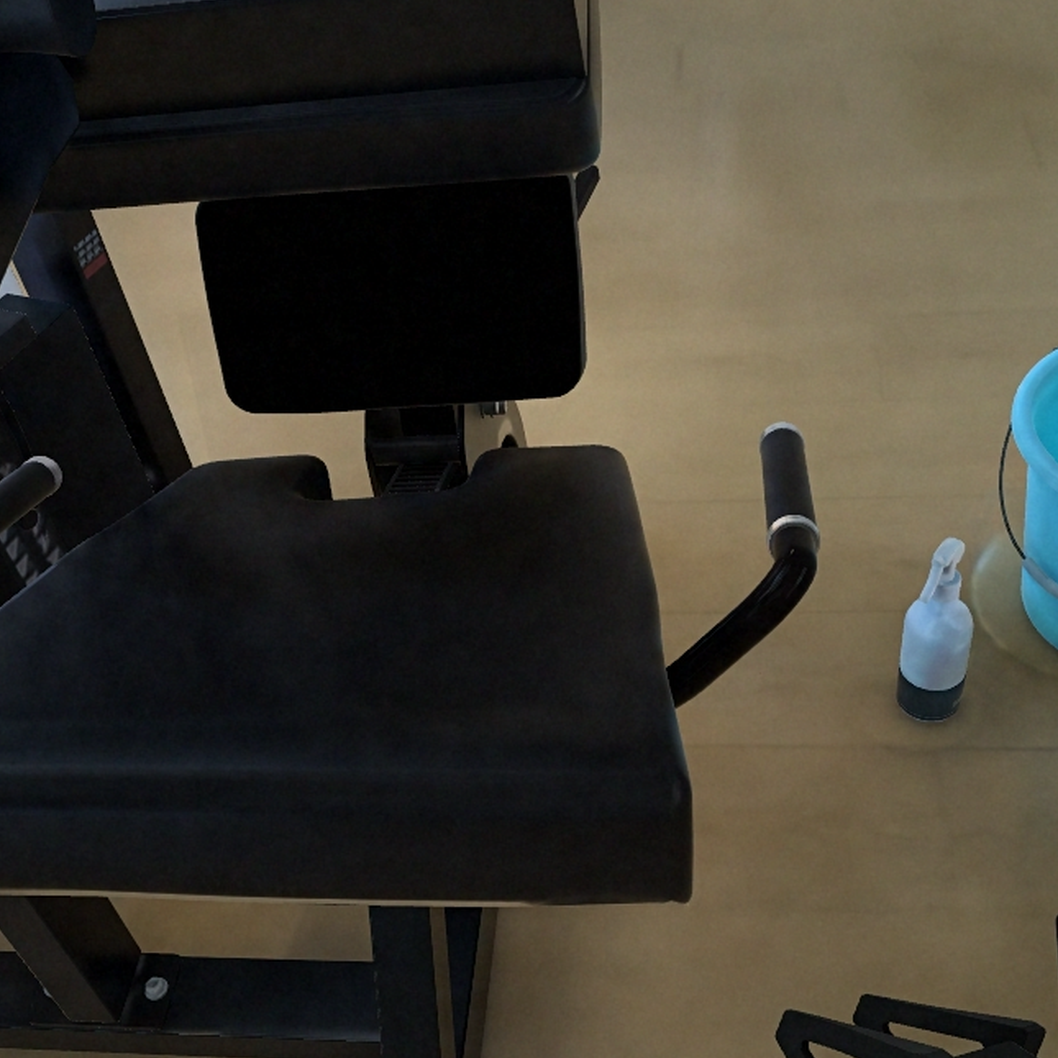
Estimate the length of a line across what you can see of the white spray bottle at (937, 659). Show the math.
Physical size ≈ 6.8 cm
Endpoints: (900, 655), (967, 663)
Apparent size = √((967 - 900)² + (663 - 655)²) = 67 px
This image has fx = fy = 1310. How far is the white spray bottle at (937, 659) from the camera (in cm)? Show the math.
Distance from the camera = focal length · physical size / apparent size = 1310 · 6.8 / 67 = 133.0 cm
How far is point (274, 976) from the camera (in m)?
1.253
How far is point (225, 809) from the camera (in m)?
0.664
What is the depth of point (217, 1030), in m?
1.222
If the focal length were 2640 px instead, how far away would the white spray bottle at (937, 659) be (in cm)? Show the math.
Distance from the camera = focal length · physical size / apparent size = 2640 · 6.8 / 67 = 267.9 cm
